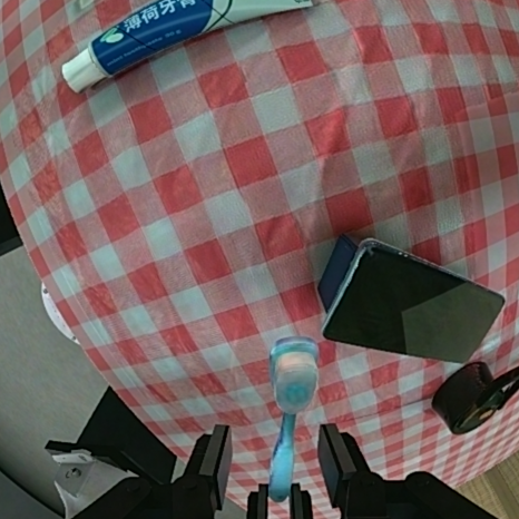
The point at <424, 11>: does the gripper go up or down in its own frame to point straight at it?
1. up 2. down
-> 1
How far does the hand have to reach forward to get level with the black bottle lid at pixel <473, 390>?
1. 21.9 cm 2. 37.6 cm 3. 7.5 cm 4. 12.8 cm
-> 4
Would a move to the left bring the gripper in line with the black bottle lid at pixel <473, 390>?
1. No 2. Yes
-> 1
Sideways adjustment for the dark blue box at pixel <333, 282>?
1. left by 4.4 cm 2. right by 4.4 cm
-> 2
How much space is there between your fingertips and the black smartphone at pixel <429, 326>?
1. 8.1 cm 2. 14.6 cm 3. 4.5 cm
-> 2
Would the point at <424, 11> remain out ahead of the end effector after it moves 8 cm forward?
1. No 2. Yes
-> 1
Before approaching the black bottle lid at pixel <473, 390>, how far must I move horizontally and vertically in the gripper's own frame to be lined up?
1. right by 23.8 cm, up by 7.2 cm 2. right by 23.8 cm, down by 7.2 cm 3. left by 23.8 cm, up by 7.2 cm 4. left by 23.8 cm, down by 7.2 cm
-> 2
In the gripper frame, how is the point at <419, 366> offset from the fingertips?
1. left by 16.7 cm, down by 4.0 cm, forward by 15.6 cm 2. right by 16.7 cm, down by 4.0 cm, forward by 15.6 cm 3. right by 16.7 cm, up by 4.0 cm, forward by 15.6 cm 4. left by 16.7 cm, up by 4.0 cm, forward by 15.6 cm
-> 2
